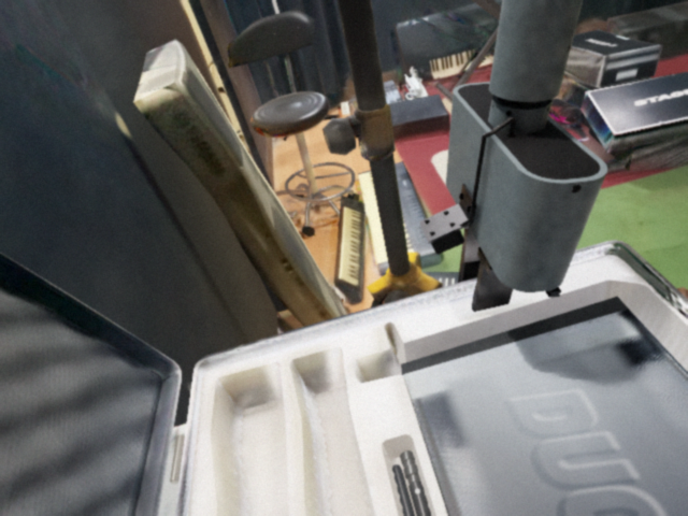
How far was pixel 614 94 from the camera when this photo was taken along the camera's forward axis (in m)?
1.780

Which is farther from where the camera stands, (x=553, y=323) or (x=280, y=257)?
(x=280, y=257)

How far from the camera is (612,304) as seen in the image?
0.349m

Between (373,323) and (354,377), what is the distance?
5.8 cm

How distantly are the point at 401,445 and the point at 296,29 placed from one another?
179.6cm

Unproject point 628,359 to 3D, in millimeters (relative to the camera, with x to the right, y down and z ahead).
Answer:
(202, 72, 313)

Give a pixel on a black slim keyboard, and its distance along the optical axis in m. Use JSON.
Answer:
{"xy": [353, 247], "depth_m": 1.716}

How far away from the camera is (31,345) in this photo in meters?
0.292

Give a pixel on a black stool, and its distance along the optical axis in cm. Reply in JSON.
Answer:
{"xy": [303, 114], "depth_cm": 166.0}

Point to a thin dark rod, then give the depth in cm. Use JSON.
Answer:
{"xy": [411, 463], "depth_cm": 30.1}

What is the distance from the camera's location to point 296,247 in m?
1.161

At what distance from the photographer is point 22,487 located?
244mm

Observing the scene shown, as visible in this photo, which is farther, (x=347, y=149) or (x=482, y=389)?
(x=347, y=149)

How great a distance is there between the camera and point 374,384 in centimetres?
34.3

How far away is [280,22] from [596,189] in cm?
178.3

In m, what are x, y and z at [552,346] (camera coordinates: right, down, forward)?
(0.158, 0.067, 0.335)

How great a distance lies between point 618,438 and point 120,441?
1.095ft

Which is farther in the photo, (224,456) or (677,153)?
(677,153)

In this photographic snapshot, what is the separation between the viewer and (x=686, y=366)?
328 millimetres

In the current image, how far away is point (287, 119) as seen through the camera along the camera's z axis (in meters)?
1.653
